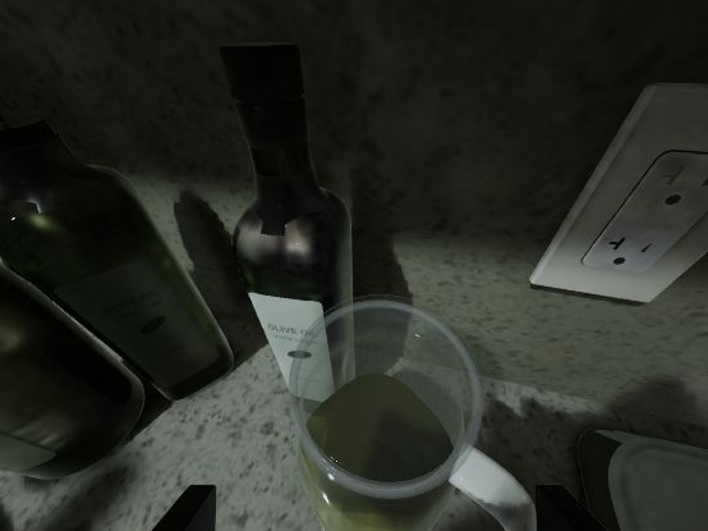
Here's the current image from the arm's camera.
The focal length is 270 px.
Q1. How far back from the lens is the slim bottle at (297,257), in centimetres? Just the number.
A1. 12

Q2. the dark green bottle at (41,191) vs the point at (663,456), which is further away
A2. point at (663,456)

Q3. What is the distance between the point at (345,60) and the point at (128,280), measured point to point, in centimetres? Just the number.
A3. 19

Q4. Checking: how far is the dark green bottle at (41,191) from the point at (122,396), in centimetres? Just the number.
A4. 19

Q5. distance from camera to the point at (142,3), in centimetres? Just the number.
A5. 14

